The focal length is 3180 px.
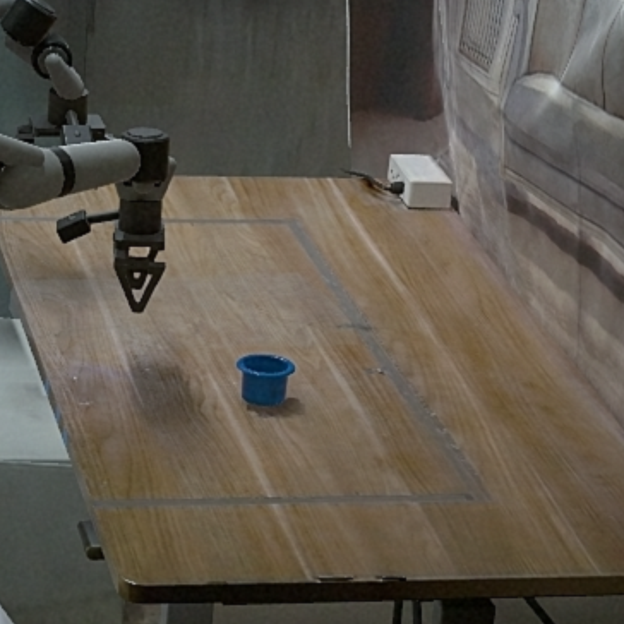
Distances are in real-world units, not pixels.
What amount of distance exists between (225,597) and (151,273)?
63.7 cm

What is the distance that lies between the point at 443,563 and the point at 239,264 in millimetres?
1027

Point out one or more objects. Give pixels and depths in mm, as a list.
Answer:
- white power outlet box (429, 192): 4974 mm
- blue container (259, 379): 4146 mm

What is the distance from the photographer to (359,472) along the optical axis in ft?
13.071

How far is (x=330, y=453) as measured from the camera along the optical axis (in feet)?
13.232

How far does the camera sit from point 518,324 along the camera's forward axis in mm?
4533

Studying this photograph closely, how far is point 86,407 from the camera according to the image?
13.486 feet

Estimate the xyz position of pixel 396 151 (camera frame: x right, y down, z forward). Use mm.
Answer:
(139, -263, 5228)

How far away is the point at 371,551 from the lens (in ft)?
12.351

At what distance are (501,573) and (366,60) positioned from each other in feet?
5.482

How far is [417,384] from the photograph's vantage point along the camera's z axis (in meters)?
4.281

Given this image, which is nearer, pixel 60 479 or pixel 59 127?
pixel 59 127

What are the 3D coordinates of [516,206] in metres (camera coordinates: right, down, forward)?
(0.296, -0.152, 4.591)

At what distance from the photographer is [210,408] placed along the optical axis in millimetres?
4140

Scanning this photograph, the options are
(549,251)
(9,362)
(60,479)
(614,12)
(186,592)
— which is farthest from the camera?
(9,362)

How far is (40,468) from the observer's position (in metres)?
5.323

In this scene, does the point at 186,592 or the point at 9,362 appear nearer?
the point at 186,592

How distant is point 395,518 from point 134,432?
38.7 centimetres
